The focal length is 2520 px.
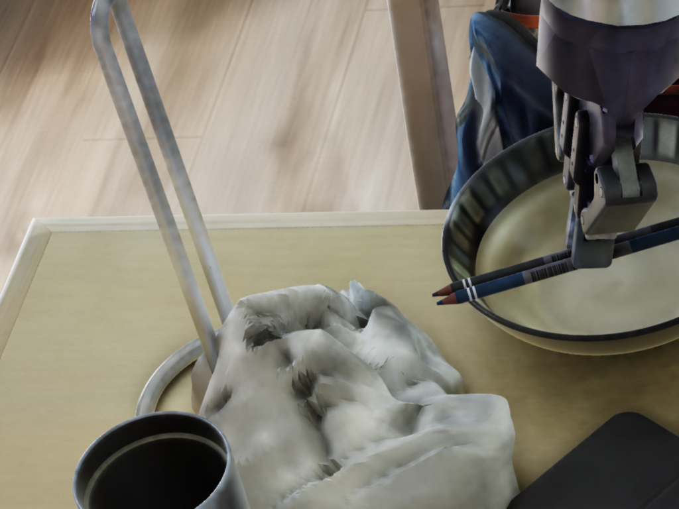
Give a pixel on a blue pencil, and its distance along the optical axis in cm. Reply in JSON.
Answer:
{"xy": [514, 278], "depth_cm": 137.8}

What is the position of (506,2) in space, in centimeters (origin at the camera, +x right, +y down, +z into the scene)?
(11.4, -17.1, 171.7)

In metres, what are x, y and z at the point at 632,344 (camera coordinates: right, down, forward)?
(0.164, 0.050, 1.414)

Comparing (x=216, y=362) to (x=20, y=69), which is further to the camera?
(x=20, y=69)

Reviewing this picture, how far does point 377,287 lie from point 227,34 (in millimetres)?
1605

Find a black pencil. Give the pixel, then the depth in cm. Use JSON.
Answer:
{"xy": [550, 260], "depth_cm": 138.1}

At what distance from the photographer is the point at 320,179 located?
2884 millimetres

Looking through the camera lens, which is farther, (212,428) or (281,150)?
(281,150)

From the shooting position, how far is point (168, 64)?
3.112 meters

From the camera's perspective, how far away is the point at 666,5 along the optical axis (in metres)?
1.229

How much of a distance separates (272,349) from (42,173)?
1.629 meters

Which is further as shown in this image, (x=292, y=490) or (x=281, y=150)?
(x=281, y=150)

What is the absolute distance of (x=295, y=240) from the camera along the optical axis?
1614 millimetres

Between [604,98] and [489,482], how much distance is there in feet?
0.767

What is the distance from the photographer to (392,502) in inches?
53.76

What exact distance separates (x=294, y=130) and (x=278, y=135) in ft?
0.065

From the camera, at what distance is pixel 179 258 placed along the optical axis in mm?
1401

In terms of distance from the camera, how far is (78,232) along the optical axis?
5.463ft

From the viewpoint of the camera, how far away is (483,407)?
140.2 cm
